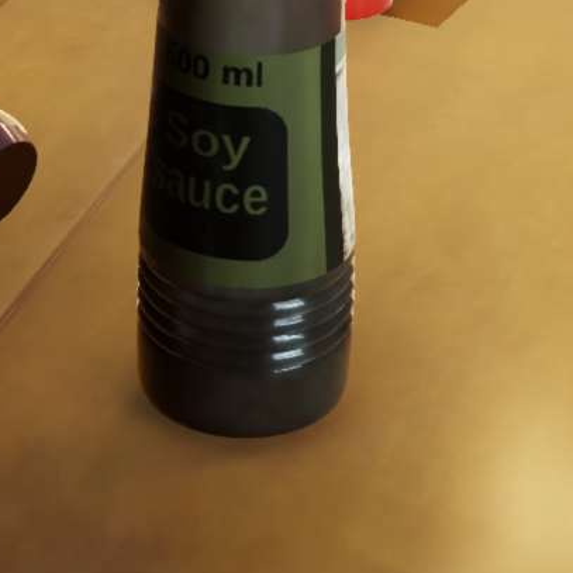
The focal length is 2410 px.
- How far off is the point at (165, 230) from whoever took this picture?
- Around 729 mm
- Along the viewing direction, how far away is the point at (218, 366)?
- Around 742 mm
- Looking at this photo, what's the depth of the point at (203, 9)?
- Around 689 mm
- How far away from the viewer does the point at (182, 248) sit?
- Around 726 mm
